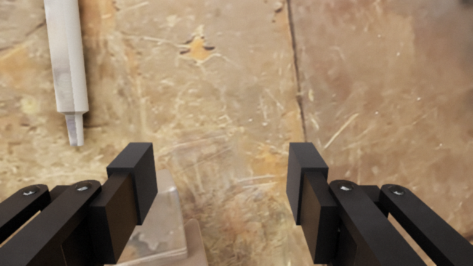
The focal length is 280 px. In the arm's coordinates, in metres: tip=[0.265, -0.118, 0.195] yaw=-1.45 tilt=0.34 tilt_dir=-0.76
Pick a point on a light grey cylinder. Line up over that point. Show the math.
Light grey cylinder: at (66, 44)
Spot straight below the gripper: (185, 125)
Gap right in the picture: about -0.072 m
Gap up in the picture: about 0.054 m
Picture right, in the arm's axes = (cos(yaw), sin(yaw)) = (cos(-1.45), sin(-1.45)) = (0.121, -0.993)
Picture up, in the arm's axes = (-sin(yaw), cos(yaw)) = (0.993, 0.121)
Move = gap right * picture right + gap up * picture up = -0.072 * (0.121, -0.993) + 0.054 * (0.993, 0.121) = (0.045, 0.078) m
New position = tip + move = (0.265, -0.118) + (0.045, 0.078) = (0.310, -0.040) m
Distance to move = sqrt(0.045^2 + 0.078^2) = 0.090 m
Lined up before moving (within 0.02 m)? 0.090 >= 0.02, so no
